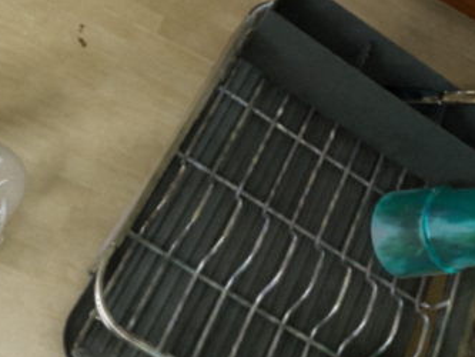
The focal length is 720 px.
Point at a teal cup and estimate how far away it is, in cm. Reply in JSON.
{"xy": [445, 240], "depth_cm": 65.7}
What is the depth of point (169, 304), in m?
0.642
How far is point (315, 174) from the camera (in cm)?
73.2
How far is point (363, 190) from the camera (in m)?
0.768
